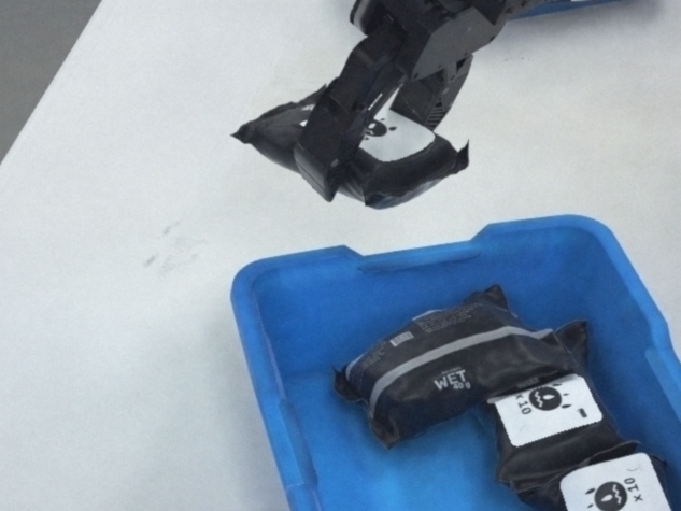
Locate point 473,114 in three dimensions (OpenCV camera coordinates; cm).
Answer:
(9.7, -10.3, 157.4)

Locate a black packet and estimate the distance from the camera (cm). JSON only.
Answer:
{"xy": [398, 145], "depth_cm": 127.4}

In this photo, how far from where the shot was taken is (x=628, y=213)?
4.823 feet

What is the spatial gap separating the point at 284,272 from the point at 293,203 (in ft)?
0.641

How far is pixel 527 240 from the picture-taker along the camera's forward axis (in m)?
1.321

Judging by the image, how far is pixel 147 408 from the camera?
1.310 m

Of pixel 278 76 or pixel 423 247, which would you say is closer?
pixel 423 247

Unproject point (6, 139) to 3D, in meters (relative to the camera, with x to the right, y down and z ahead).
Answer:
(-0.455, -0.159, 2.946)

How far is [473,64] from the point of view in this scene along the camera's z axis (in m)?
1.631

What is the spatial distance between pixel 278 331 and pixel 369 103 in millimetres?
168

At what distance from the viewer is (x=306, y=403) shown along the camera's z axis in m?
1.308

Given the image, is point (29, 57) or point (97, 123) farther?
point (29, 57)

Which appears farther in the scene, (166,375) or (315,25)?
(315,25)

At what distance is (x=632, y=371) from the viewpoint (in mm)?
1264

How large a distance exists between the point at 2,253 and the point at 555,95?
43.0 cm

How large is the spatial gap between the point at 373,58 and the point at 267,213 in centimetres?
31.0

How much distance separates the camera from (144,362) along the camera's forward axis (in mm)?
1346

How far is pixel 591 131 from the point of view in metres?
1.553
